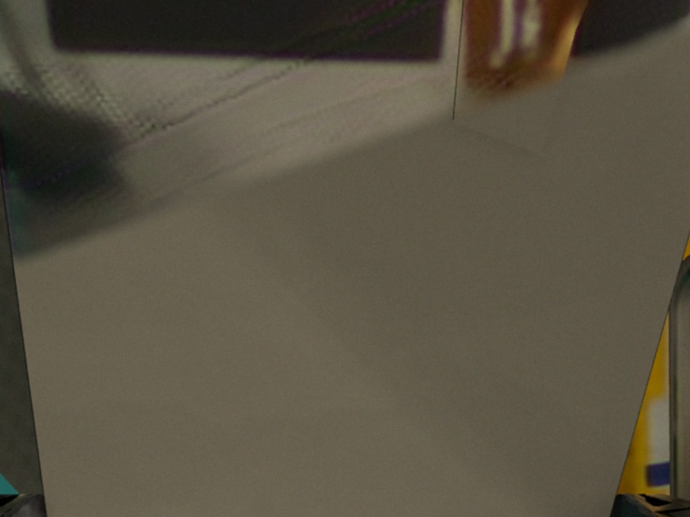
Of pixel (252,394) and pixel (162,48), which is a longer way from the camera?

pixel (252,394)

Depth estimate for pixel (442,449), please. (in m) Just the number.

0.132

Depth of pixel (368,251) from the viewer, in m? Just the number.

0.115

